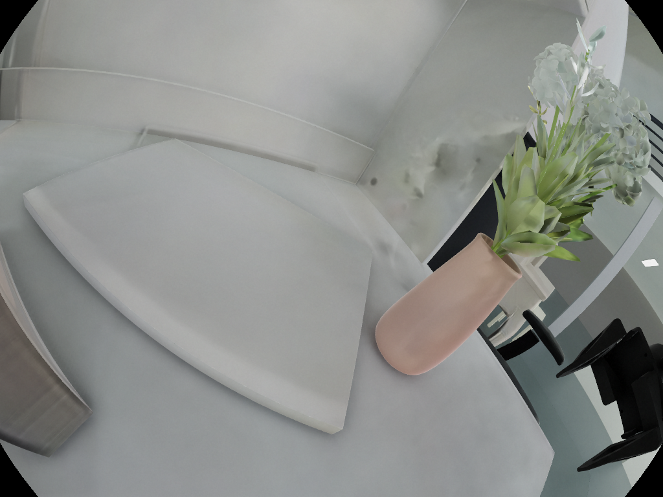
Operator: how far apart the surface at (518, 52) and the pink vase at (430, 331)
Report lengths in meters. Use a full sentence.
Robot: The distance separating the surface at (518, 52) and the pink vase at (430, 331) is roughly 0.423 metres.
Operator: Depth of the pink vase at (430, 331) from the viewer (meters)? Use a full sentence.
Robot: The pink vase at (430, 331) appears at a camera distance of 0.175 metres.
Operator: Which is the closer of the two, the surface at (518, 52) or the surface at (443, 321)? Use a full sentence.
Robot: Comparing how far the surface at (518, 52) and the surface at (443, 321) are from the camera, the nearer is the surface at (443, 321).
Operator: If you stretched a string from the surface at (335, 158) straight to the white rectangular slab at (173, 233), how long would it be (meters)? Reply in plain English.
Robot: Straight-line distance, the surface at (335, 158) to the white rectangular slab at (173, 233): 0.349 metres.
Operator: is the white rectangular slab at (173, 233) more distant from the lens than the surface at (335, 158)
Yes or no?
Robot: No
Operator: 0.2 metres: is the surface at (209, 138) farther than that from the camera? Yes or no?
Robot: Yes
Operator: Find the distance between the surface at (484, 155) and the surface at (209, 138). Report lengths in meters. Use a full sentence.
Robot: From the surface at (484, 155) to the surface at (209, 138) it is 0.400 metres.
